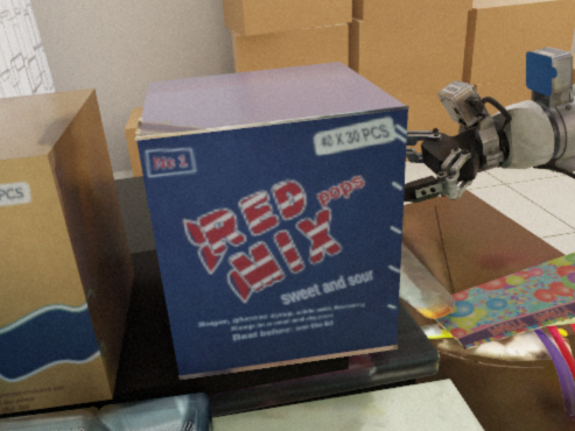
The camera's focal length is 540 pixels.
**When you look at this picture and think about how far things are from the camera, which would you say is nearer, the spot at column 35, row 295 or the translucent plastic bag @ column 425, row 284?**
spot at column 35, row 295

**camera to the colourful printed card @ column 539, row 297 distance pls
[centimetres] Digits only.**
83

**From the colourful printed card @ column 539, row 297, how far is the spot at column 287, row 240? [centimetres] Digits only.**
50

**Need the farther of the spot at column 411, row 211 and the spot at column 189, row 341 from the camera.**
spot at column 411, row 211

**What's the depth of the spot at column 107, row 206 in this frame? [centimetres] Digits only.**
63

